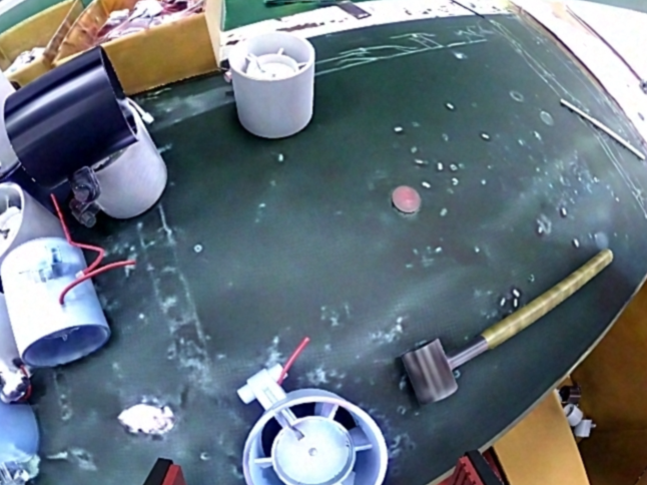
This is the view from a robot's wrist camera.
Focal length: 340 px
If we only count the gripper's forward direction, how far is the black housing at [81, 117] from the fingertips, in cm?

Estimated 4.3 cm.

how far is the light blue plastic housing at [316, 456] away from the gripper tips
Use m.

Distance is 0.034 m.

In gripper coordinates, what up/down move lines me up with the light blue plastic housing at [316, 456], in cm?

Shift 2.3 cm down.

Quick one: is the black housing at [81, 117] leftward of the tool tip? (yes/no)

Yes

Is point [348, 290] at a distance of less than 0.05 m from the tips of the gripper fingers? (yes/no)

No

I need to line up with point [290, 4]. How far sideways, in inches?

0.6 in left to line up with point [290, 4].

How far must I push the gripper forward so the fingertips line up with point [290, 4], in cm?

Point [290, 4]: 30.2 cm.

